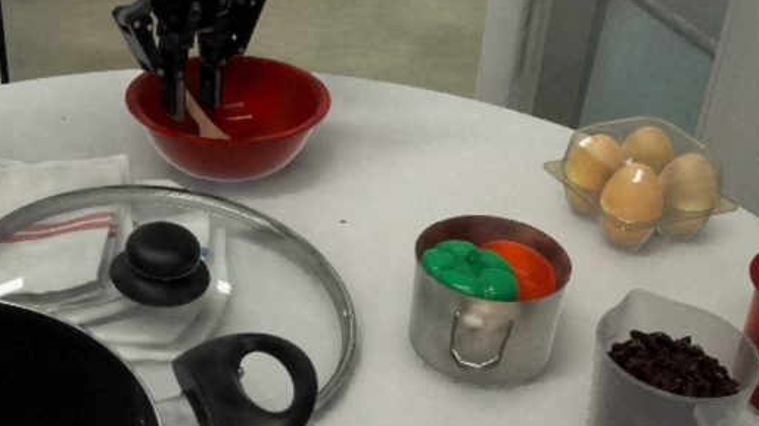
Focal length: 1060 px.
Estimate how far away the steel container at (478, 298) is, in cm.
62.2
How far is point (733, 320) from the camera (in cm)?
70.9
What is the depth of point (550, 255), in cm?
66.2
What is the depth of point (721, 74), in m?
1.192
